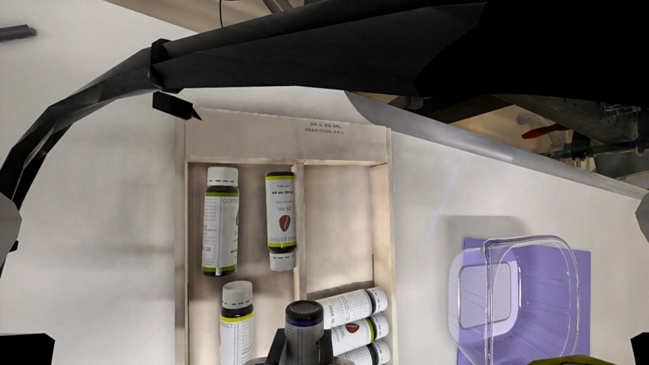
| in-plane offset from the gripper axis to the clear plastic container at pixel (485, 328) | 16.7 cm to the right; 3.4 cm down |
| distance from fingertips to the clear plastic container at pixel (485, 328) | 19.2 cm |
